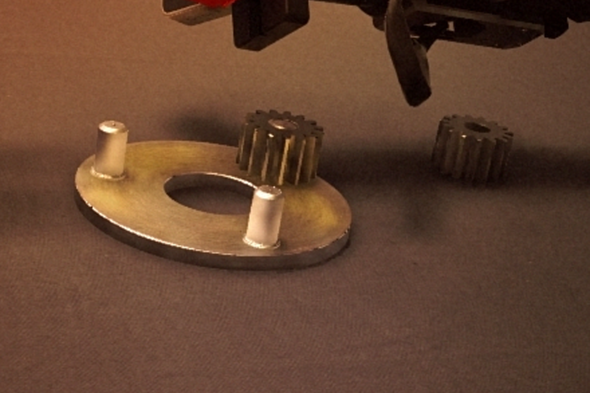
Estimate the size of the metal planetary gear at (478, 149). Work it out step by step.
Physical size ≈ 4.2 cm
Edges: (435, 139), (508, 157)
Size in the image = √((508 - 435)² + (157 - 139)²) = 75 px
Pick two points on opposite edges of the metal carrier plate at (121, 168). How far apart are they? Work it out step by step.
Physical size ≈ 13.6 cm
Edges: (75, 176), (348, 234)
Size in the image = √((348 - 75)² + (234 - 176)²) = 279 px
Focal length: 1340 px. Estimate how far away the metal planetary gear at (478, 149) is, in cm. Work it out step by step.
Distance from the camera = focal length · physical size / size in the image = 1340 · 4.2 / 75 = 75.0 cm
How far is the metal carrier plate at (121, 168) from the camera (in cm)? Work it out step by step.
Distance from the camera = focal length · physical size / size in the image = 1340 · 13.6 / 279 = 65.3 cm
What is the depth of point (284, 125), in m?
0.69
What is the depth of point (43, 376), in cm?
49.9
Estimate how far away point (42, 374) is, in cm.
49.9
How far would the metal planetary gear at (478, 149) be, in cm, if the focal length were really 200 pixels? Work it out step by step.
Distance from the camera = focal length · physical size / size in the image = 200 · 4.2 / 75 = 11.2 cm
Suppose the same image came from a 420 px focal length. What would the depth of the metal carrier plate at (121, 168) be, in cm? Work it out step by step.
Distance from the camera = focal length · physical size / size in the image = 420 · 13.6 / 279 = 20.5 cm
